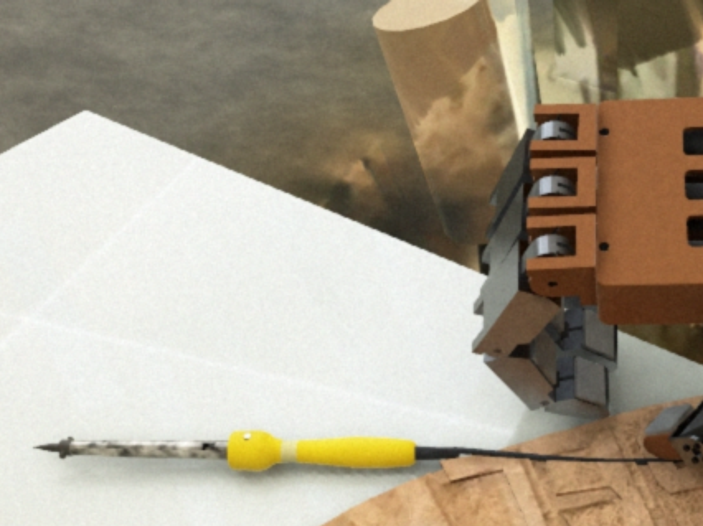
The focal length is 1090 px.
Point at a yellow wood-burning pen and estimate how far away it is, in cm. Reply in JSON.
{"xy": [254, 455], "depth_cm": 61.9}
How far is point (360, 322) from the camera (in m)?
0.73
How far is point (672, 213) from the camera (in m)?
0.53
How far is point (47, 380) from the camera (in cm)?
70.5
